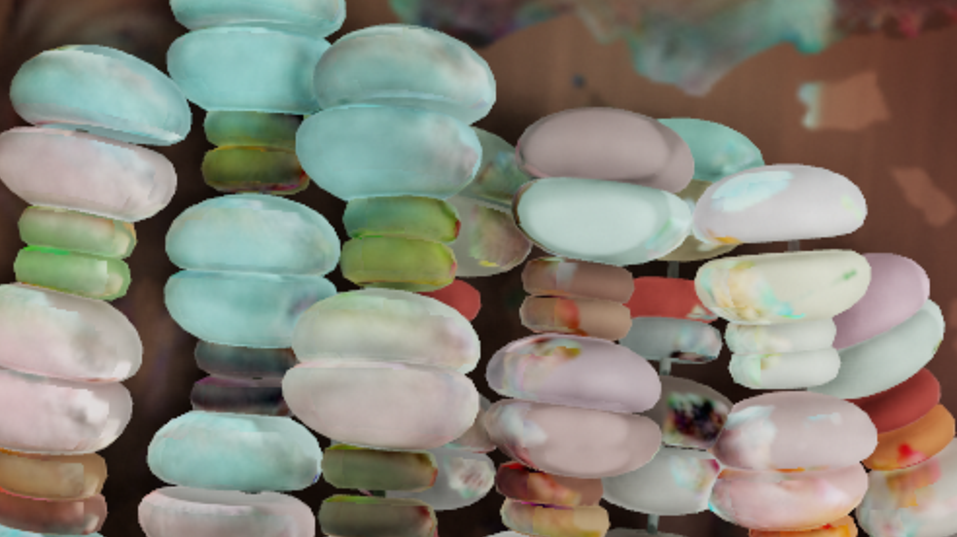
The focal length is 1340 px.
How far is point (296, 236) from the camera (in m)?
0.198
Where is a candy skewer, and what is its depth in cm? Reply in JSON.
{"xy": [388, 357], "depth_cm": 18.4}
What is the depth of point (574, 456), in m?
0.193
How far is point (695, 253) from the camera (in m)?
0.218
